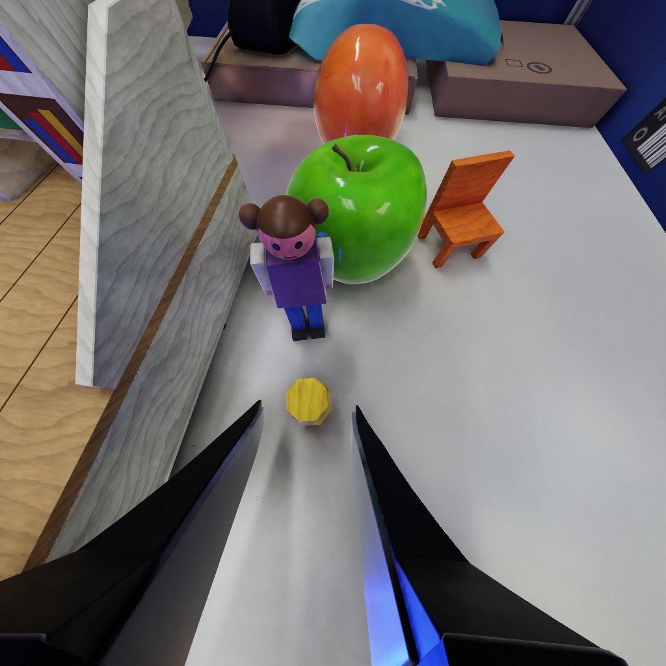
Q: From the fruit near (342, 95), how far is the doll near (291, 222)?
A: 6.1 inches
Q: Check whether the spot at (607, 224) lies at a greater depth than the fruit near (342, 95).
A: yes
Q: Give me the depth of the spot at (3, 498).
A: 2.6 inches
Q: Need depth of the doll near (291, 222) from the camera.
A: 2.6 inches
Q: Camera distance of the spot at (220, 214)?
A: 4.9 inches
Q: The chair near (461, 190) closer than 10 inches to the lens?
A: yes
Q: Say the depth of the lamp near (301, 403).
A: 3.7 inches
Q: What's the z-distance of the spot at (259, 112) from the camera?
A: 9.6 inches
